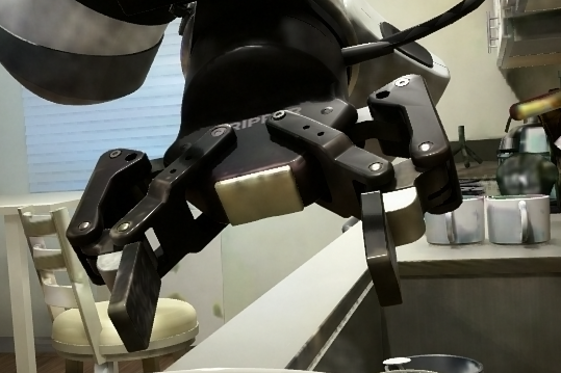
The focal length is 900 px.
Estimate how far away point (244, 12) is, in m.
0.400
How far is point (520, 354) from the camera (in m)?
1.187
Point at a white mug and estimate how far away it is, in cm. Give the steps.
Pixel: (507, 229)
Opposite edges: (487, 220), (550, 220)
Size in pixels = 550 − 487 = 63 px
Real size ≈ 8.6 cm
Distance = focal length × real size / size in pixels = 900 × 8.6 / 63 = 122.9 cm
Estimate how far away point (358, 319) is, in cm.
102.5
